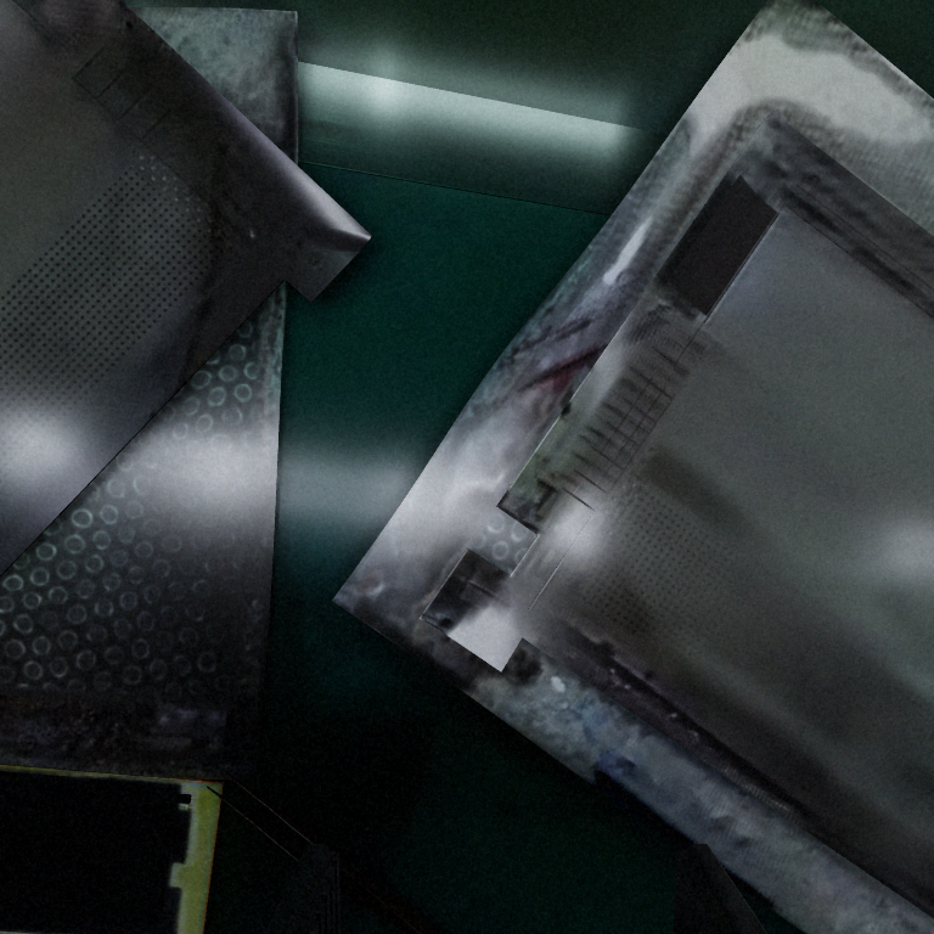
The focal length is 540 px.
Would moving the gripper 0.05m in its pointing direction leave it still before the point at (276,875)? Write 1 for yes and 0 for no.
1
how much do we translate the arm in the plane normal to the approach direction to target the point at (276,875)
Use metres. Answer in a sentence.
The alignment correction needed for the point at (276,875) in the end effector's frame is 0.085m left and 0.075m down.
wrist cam says up or down from the tool axis for the point at (705,178)? Answer in a sentence.
In image space, the end effector points at the point at (705,178) after moving up.
How much lateral travel brings the tool tip in line with the point at (352,483)? Use metres. Answer in a sentence.
To line the gripper up with the point at (352,483), it needs to move 0.055m left.
How far must I translate sideways so my jaws align with the point at (705,178)? Use metres. Answer in a sentence.
To line the gripper up with the point at (705,178), it needs to move 0.081m right.
